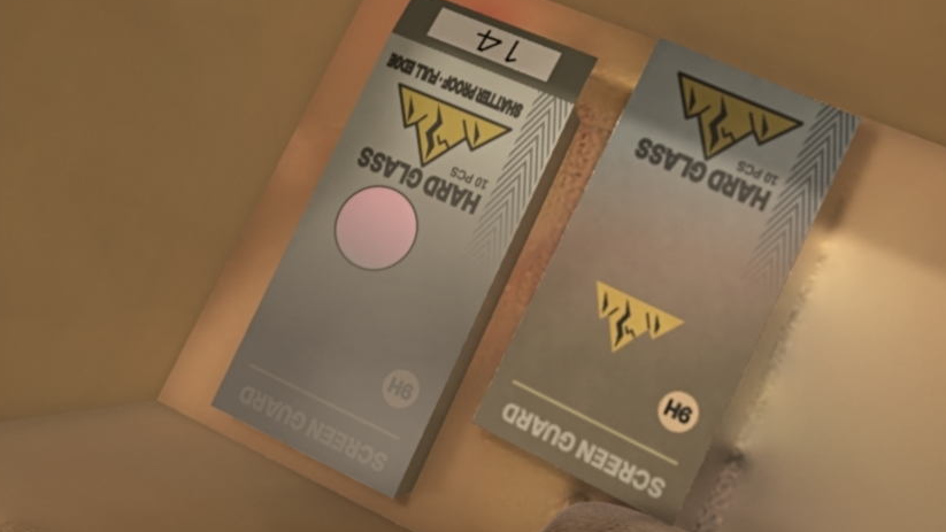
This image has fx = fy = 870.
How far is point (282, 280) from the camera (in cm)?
38.4
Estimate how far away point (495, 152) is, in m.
0.380
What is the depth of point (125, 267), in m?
0.349
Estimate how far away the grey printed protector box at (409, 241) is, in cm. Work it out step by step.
Actual size ≈ 20.8 cm
Opposite edges: (307, 454), (514, 26)
Size in the image = √((514 - 307)² + (454 - 26)²) = 475 px
Distance = focal length · actual size / size in the image = 870 · 20.8 / 475 = 38.1 cm
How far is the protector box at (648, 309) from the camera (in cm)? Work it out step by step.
Actual size ≈ 18.3 cm
Opposite edges: (571, 474), (757, 77)
Size in the image = √((757 - 571)² + (474 - 77)²) = 438 px
Distance = focal length · actual size / size in the image = 870 · 18.3 / 438 = 36.3 cm
